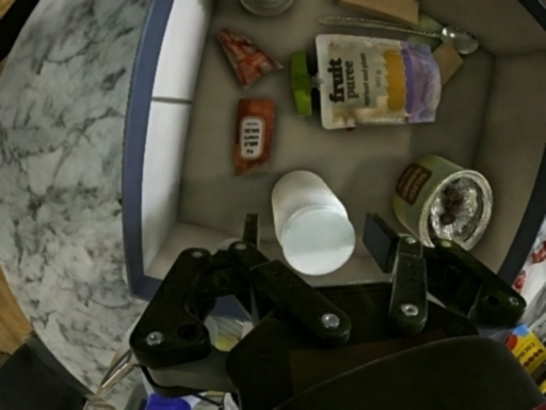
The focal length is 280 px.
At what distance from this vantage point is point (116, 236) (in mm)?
267

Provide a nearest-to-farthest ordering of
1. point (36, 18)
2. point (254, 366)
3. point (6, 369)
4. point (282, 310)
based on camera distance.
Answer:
point (254, 366) < point (282, 310) < point (36, 18) < point (6, 369)

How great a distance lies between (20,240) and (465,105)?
0.571 meters

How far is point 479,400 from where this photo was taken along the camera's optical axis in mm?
25

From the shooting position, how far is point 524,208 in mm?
177

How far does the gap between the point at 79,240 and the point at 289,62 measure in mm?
296

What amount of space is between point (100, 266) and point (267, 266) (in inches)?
10.95

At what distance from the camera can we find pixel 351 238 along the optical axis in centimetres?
16.9

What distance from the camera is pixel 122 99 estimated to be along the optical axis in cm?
22.0

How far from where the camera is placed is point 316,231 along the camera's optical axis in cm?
16.6

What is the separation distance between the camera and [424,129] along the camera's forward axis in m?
0.239

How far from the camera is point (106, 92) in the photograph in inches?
8.49

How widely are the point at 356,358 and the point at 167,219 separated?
0.655 ft

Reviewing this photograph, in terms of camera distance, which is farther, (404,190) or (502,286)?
(404,190)

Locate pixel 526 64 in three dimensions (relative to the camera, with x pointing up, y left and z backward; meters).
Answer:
(0.140, -0.253, -0.167)

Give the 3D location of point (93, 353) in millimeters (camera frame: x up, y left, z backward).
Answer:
(-242, 292, -337)

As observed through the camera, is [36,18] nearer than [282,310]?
No
